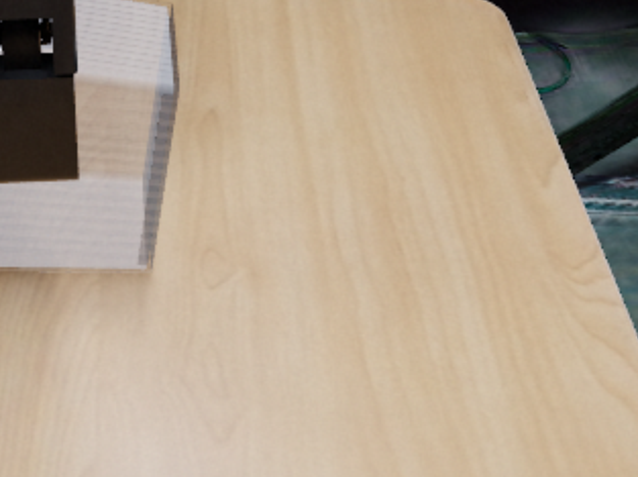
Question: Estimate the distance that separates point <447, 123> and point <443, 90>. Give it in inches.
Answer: It comes to 1.4 inches.

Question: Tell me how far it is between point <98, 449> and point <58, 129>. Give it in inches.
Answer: About 4.8 inches apart.

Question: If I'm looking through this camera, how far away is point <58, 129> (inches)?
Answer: Depth: 23.5 inches.

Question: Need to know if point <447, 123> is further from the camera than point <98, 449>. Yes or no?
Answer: yes

